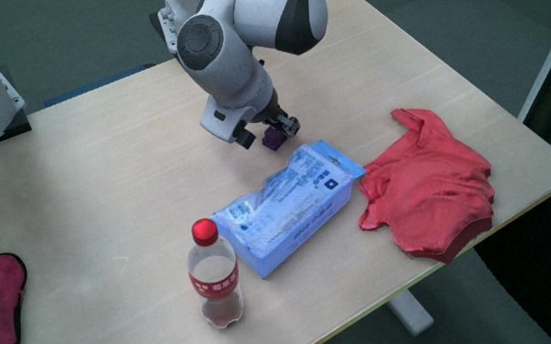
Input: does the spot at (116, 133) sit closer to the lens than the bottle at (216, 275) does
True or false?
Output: False
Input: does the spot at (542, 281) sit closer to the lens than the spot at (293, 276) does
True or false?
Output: False
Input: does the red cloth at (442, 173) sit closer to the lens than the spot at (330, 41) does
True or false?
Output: True
